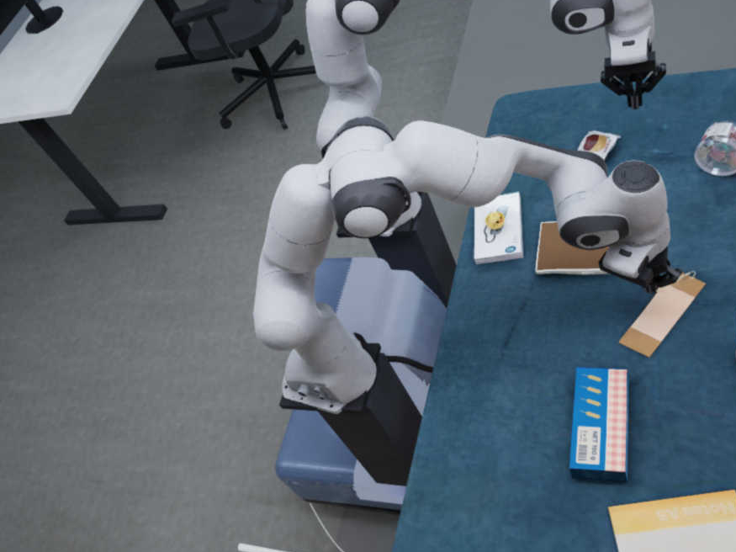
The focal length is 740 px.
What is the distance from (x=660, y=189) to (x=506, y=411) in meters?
0.539

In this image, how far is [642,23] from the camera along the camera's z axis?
1.376m

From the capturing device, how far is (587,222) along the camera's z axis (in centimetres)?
123.2

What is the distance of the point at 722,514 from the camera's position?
1.236 meters

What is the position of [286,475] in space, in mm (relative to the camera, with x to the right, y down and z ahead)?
(-234, 573, 2122)

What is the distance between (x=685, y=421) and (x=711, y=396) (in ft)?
0.225

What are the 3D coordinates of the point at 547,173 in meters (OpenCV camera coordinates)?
(0.313, -0.178, 1.308)

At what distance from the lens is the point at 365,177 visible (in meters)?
1.124

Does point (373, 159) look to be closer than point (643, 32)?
Yes

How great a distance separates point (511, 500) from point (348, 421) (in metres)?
0.450

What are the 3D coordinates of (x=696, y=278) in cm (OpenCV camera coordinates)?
(67.3, 0.4, 153.2)

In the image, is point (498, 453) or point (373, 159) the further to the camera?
point (498, 453)

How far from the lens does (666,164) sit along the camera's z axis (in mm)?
1738

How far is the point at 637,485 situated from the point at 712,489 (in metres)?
0.122

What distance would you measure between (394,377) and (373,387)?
0.376ft

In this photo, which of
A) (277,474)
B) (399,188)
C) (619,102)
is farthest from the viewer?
(277,474)

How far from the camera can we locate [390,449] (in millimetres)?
1772

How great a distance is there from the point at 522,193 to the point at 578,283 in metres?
0.315

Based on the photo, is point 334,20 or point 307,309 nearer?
point 307,309

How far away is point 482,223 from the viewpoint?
1788 mm

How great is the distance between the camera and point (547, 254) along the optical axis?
1668 mm

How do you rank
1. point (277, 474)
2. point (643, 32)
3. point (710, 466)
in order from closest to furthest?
point (710, 466) < point (643, 32) < point (277, 474)

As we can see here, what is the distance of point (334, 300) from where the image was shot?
1.804 m
